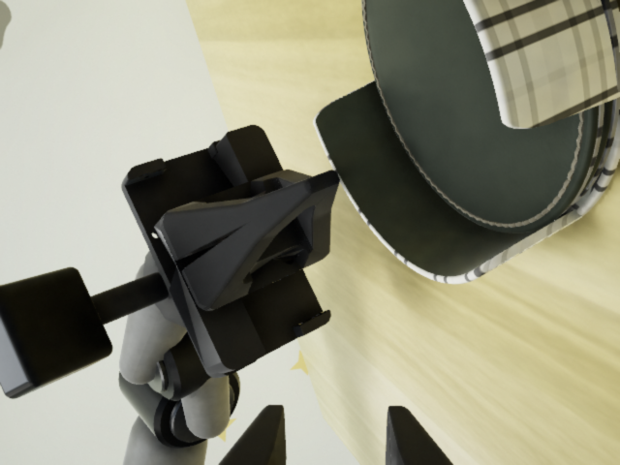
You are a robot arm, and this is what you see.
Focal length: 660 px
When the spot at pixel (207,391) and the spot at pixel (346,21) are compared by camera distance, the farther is the spot at pixel (207,391).
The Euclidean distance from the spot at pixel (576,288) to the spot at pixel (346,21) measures 14.0 cm.
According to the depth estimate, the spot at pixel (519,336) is 24.1 cm from the camera.
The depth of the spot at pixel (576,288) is 19.8 cm.
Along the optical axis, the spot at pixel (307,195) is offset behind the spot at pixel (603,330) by 3.2 cm.
